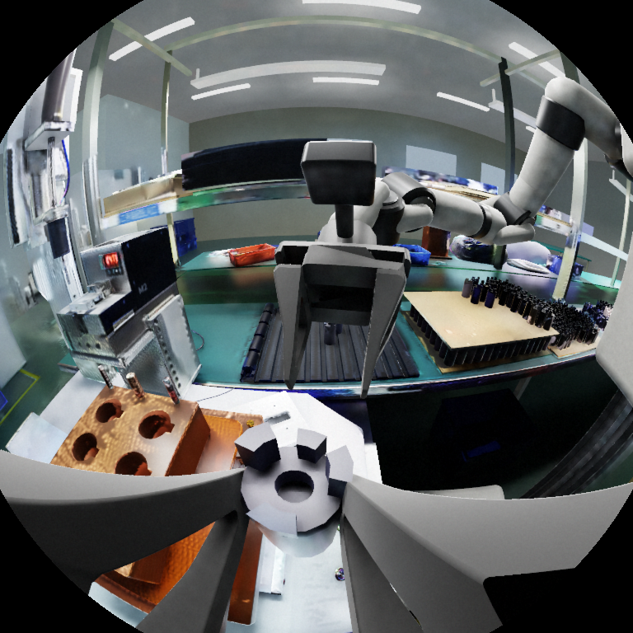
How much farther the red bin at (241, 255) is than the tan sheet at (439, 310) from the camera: 59.0 centimeters.
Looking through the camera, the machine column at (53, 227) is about 17.5 centimeters away.
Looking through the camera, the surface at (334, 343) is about 58.9 centimeters away.
